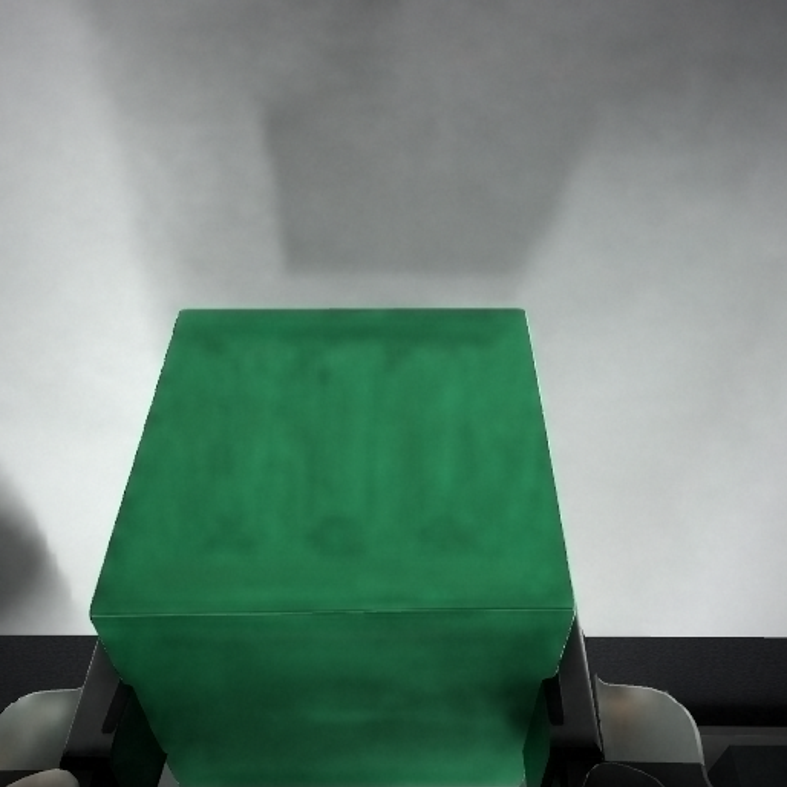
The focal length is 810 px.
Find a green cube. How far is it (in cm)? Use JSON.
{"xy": [302, 600], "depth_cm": 9.0}
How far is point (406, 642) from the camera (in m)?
0.10
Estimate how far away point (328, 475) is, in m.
0.10
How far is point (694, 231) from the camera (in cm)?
18.6
